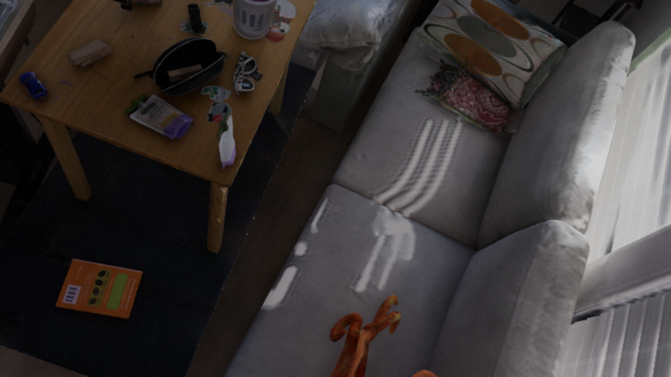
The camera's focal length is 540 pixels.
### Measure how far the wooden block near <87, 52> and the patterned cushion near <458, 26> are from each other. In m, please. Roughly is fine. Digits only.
1.3

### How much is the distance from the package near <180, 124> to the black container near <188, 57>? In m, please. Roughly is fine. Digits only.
0.2

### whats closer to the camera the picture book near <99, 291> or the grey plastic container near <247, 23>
grey plastic container

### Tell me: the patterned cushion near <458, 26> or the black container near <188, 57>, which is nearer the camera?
black container

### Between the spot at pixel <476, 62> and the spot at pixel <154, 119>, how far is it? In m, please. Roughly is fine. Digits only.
1.3

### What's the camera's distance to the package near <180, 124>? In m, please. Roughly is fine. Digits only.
1.1

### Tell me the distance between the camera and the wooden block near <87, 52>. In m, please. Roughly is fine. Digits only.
1.2

